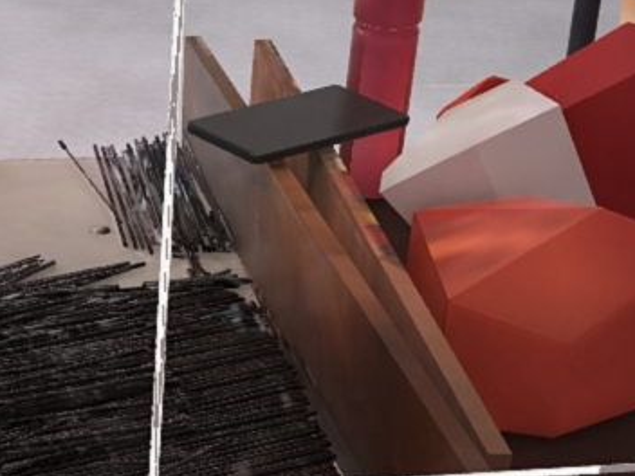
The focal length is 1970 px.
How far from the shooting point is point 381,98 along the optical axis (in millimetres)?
1732

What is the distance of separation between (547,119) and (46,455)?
0.501 m

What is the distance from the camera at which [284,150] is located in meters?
1.555

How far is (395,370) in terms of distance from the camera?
129.9 cm

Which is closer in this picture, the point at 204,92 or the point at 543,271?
the point at 543,271

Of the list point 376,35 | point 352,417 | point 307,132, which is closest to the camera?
point 352,417

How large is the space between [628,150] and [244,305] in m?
0.386

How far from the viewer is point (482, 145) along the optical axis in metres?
1.541

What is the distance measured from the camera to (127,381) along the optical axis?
1420 mm

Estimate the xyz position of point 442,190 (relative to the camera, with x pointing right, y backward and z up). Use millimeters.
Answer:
(98, -1558, 37)

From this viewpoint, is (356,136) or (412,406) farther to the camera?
(356,136)

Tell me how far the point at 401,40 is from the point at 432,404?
532mm

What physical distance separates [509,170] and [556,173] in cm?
5.5

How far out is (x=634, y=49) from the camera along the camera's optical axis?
68.17 inches

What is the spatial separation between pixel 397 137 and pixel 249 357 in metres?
0.339

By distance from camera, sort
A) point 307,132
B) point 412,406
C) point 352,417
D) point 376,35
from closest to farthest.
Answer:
1. point 412,406
2. point 352,417
3. point 307,132
4. point 376,35

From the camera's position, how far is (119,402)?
141.2 cm

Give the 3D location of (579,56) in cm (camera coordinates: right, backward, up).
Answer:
(23.2, -176.6, 16.0)

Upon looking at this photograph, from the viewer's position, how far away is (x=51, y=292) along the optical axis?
5.122 ft

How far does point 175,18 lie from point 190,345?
73.9 centimetres

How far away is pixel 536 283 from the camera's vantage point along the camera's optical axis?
142.2cm

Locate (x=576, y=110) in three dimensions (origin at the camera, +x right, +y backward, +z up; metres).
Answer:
(0.221, -1.708, 0.109)
